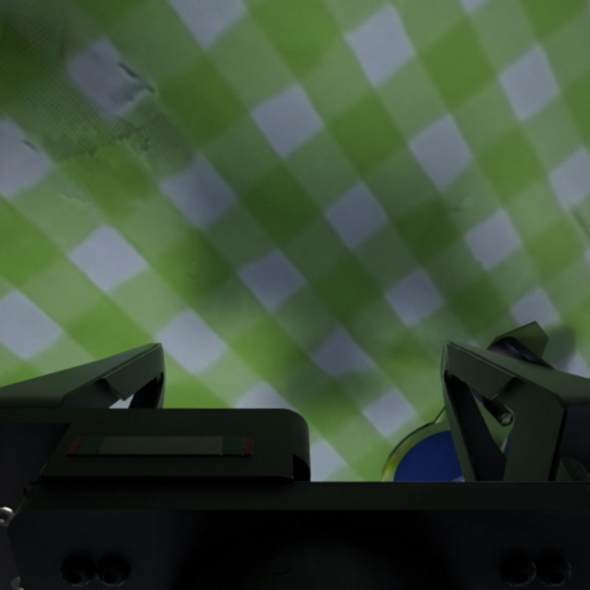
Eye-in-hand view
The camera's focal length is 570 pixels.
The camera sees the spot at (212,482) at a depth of 9.7 cm.
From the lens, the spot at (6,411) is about 11.3 cm away.
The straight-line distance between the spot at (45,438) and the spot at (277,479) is 4.8 cm.
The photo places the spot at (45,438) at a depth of 11.1 cm.
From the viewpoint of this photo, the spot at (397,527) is 9.3 cm away.
